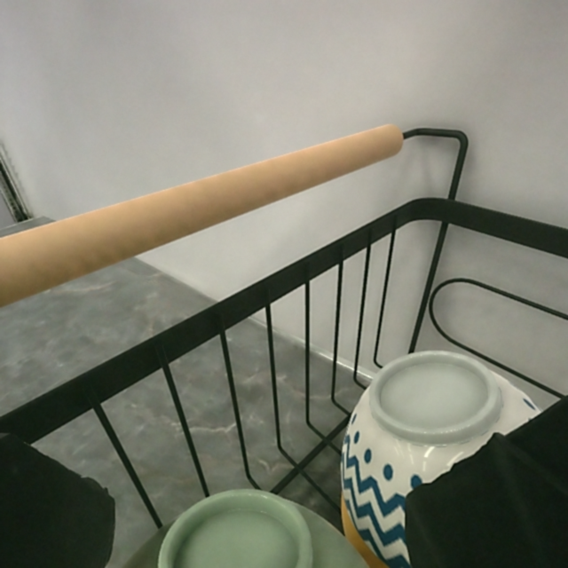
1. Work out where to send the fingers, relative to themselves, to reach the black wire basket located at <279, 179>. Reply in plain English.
In the end effector's own frame, reaching the black wire basket takes a move of 0.004 m to the right, 0.090 m up and 0.068 m forward.
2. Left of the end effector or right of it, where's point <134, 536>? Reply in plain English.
Relative to the gripper, point <134, 536> is on the left.
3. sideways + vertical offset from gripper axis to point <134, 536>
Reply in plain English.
To center point <134, 536> on the tool axis, the gripper moves 0.084 m to the left and 0.108 m down.
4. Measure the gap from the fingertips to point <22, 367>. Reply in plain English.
The distance separating point <22, 367> from the fingertips is 0.356 m.
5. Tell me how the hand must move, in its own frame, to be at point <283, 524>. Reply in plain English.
In the end effector's own frame, reaching point <283, 524> takes a move of 0.006 m to the right, 0.046 m down and 0.052 m forward.
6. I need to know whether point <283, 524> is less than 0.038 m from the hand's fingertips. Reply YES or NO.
NO
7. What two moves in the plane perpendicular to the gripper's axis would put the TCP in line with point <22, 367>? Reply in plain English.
In gripper coordinates, pointing the fingers straight at point <22, 367> calls for a shift of 0.244 m to the left and 0.037 m down.
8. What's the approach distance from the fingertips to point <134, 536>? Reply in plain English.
The approach-axis offset between the TCP and point <134, 536> is 0.130 m.
